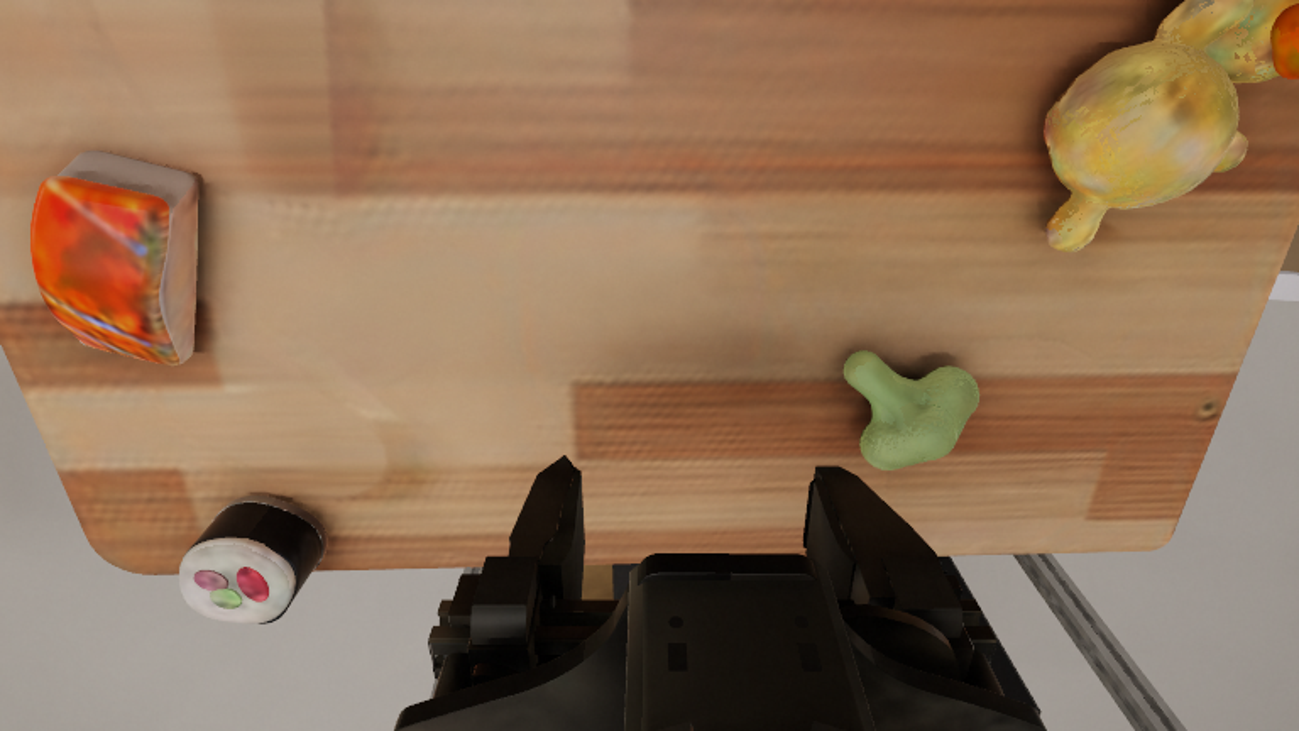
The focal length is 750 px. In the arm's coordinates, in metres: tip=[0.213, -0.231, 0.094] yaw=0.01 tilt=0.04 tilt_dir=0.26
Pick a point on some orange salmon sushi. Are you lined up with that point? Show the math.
Orange salmon sushi: pixel (85, 271)
Spot straight below the gripper: (673, 361)
Offset right in the picture ≈ -0.154 m
Offset up in the picture ≈ 0.041 m
Picture right, in the arm's axes = (cos(yaw), sin(yaw)) = (cos(0.01), sin(0.01)) = (1.000, 0.010)
Picture up, in the arm's axes = (-sin(yaw), cos(yaw)) = (-0.010, 1.000)
Move = offset right × picture right + offset up × picture up = -0.154 × (1.000, 0.010) + 0.041 × (-0.010, 1.000) = (-0.154, 0.039) m
Goal = tip + move = (0.213, -0.231) + (-0.154, 0.039) = (0.059, -0.192) m
Distance to move = √((-0.154)² + 0.039²) = 0.159 m
Lined up (within 0.02 m)? 0.159 ≥ 0.02, so no
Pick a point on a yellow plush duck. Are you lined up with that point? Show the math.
Yellow plush duck: pixel (1166, 148)
Spot straight below the gripper: (673, 361)
Offset right in the picture ≈ 0.112 m
Offset up in the picture ≈ 0.073 m
Picture right, in the arm's axes = (cos(yaw), sin(yaw)) = (cos(0.01), sin(0.01)) = (1.000, 0.010)
Picture up, in the arm's axes = (-sin(yaw), cos(yaw)) = (-0.010, 1.000)
Move = offset right × picture right + offset up × picture up = 0.112 × (1.000, 0.010) + 0.073 × (-0.010, 1.000) = (0.111, 0.074) m
Goal = tip + move = (0.213, -0.231) + (0.111, 0.074) = (0.324, -0.157) m
Distance to move = √(0.111² + 0.074²) = 0.133 m
Lined up (within 0.02 m)? 0.133 ≥ 0.02, so no
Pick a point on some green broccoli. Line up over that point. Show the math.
Green broccoli: pixel (915, 406)
Spot straight below the gripper: (673, 361)
Offset right in the picture ≈ 0.072 m
Offset up in the picture ≈ -0.007 m
Picture right, in the arm's axes = (cos(yaw), sin(yaw)) = (cos(0.01), sin(0.01)) = (1.000, 0.010)
Picture up, in the arm's axes = (-sin(yaw), cos(yaw)) = (-0.010, 1.000)
Move = offset right × picture right + offset up × picture up = 0.072 × (1.000, 0.010) + (-0.007) × (-0.010, 1.000) = (0.072, -0.006) m
Goal = tip + move = (0.213, -0.231) + (0.072, -0.006) = (0.285, -0.237) m
Distance to move = √(0.072² + (-0.006)²) = 0.072 m
Lined up already (within 0.02 m)? 0.072 ≥ 0.02, so no
